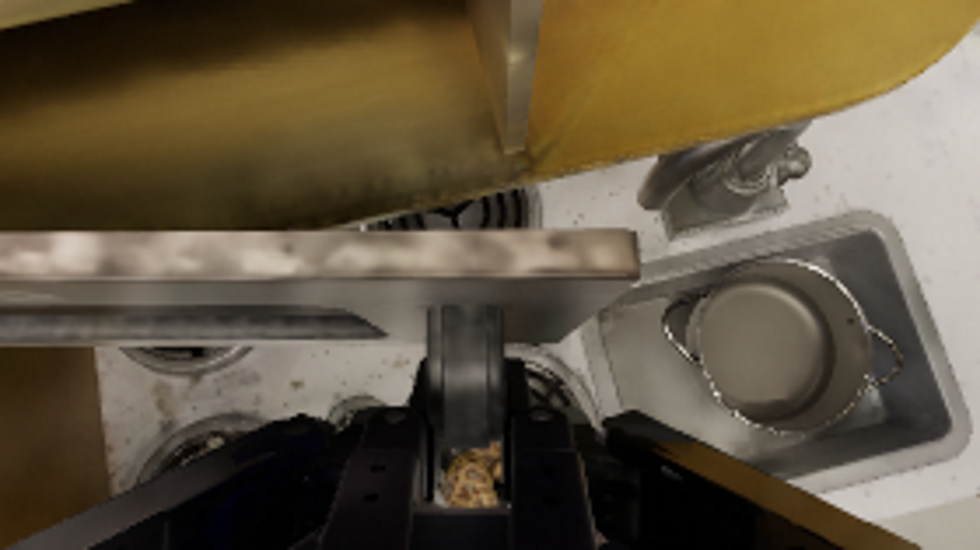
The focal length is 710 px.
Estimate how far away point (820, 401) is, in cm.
55.5
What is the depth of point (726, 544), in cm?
11.8
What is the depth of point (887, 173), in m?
0.549
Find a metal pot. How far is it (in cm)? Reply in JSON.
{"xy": [803, 341], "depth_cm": 58.3}
